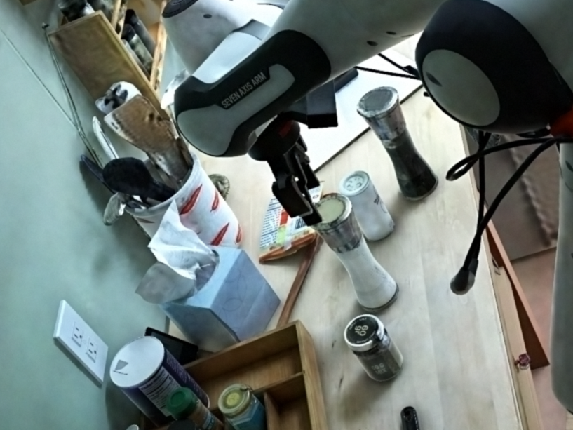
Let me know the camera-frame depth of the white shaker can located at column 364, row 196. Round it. Approximately 1.5 meters
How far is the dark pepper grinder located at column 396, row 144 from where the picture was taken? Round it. Approximately 1.5 meters
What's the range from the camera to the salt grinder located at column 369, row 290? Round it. Approximately 1.4 meters
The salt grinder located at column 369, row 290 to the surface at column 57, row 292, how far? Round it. Approximately 0.4 meters
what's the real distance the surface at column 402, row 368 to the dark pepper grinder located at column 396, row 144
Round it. Approximately 0.3 meters
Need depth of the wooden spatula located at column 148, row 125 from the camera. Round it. Approximately 1.6 meters
